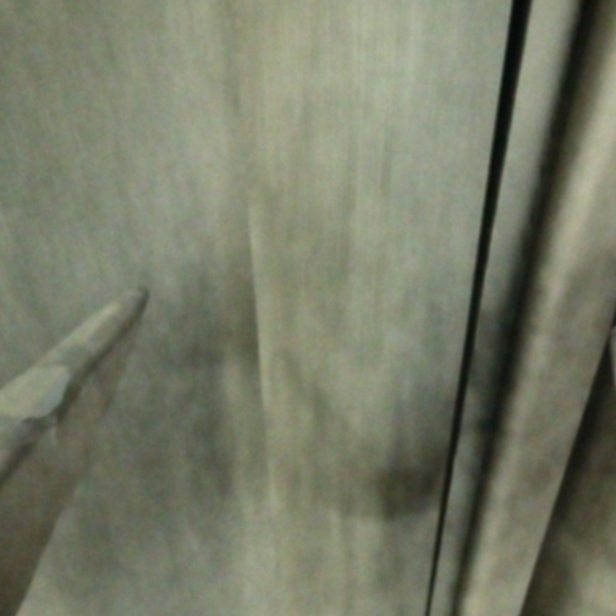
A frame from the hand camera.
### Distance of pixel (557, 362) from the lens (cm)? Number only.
22.4

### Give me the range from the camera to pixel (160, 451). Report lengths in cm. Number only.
34.2

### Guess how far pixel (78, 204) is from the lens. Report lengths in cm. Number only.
23.6

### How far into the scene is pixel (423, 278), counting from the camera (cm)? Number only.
13.9

